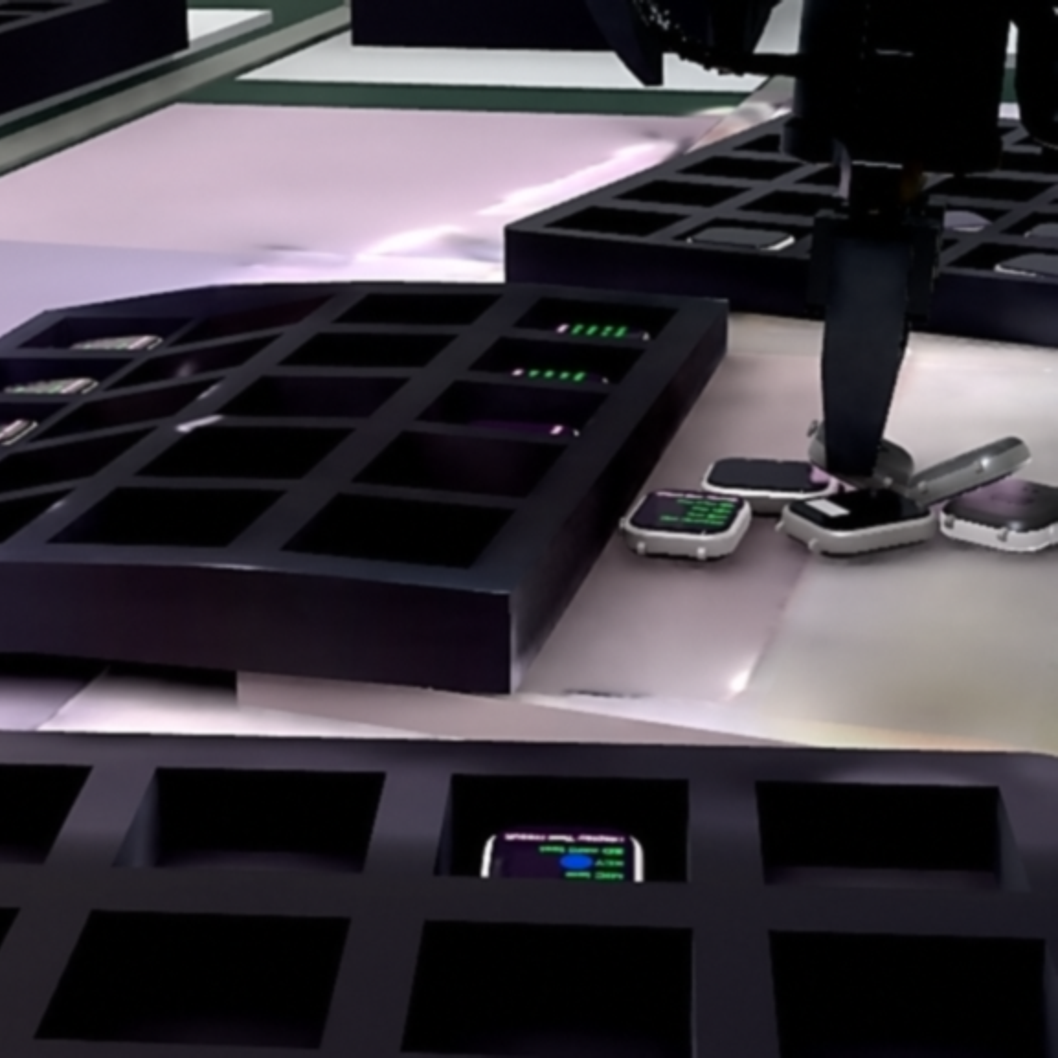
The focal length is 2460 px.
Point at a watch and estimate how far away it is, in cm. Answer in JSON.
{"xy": [871, 533], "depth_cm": 79.2}
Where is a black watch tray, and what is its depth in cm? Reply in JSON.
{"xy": [292, 559], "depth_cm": 71.7}
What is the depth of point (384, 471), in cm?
82.7
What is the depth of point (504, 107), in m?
1.781
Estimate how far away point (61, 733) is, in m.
0.616
